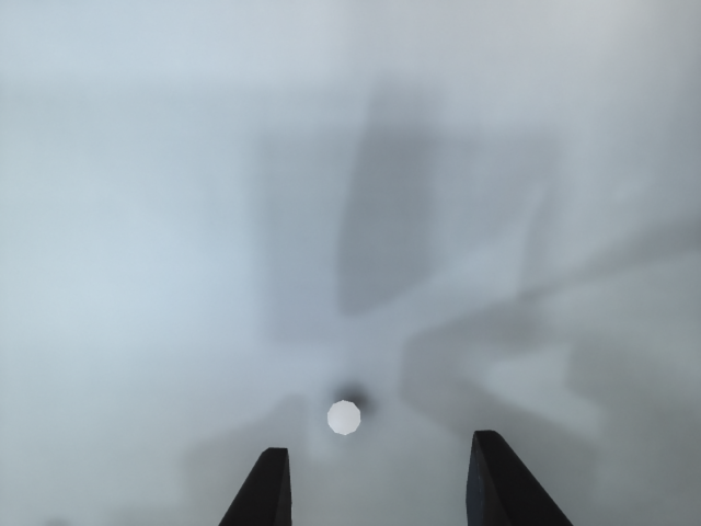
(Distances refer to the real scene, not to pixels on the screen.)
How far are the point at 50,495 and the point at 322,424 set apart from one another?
5.5 cm

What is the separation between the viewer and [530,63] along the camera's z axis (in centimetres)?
10.1

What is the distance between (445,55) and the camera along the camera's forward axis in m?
0.101

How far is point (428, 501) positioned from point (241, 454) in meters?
0.037

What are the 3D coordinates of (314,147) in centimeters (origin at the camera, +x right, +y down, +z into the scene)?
(-0.5, -1.6, 10.7)

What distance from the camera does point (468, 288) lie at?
0.394 ft

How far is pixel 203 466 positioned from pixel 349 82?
0.254ft

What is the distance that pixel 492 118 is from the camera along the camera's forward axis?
0.105m

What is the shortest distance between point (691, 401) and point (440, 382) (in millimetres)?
44

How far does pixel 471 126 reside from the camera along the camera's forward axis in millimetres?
106

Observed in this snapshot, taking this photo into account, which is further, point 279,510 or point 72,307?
point 72,307

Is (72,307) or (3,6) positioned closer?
(3,6)

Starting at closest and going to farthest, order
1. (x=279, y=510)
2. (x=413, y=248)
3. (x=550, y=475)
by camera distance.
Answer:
(x=279, y=510) → (x=413, y=248) → (x=550, y=475)

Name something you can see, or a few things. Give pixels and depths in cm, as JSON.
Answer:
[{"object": "small white round disc", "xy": [344, 424], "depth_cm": 12.7}]

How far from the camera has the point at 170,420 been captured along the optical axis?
135mm

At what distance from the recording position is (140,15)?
0.098 m

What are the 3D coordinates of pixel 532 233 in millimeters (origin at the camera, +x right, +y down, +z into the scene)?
(27, -4, 115)

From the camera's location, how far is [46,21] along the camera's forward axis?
0.098m
